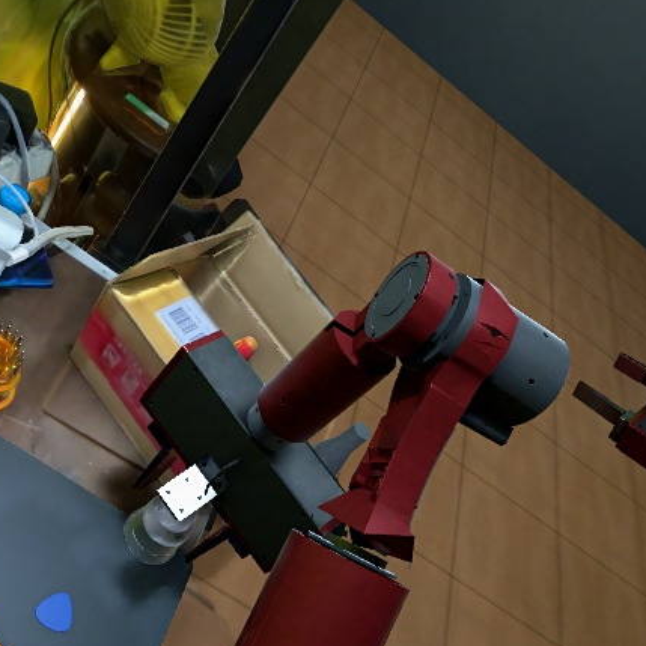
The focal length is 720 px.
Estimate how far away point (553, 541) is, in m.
2.198
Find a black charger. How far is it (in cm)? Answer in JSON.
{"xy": [29, 118], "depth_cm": 71.6}
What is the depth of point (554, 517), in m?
2.268
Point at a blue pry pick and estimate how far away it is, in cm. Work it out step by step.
Location: (48, 616)
Edge pixels: (44, 626), (70, 600)
Apparent span = sqrt((70 - 44)**2 + (626 - 600)**2) = 37 px
Real span ~ 2.8 cm
Depth = focal length * real span / apparent span = 720 * 2.8 / 37 = 54.5 cm
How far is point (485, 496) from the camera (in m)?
2.135
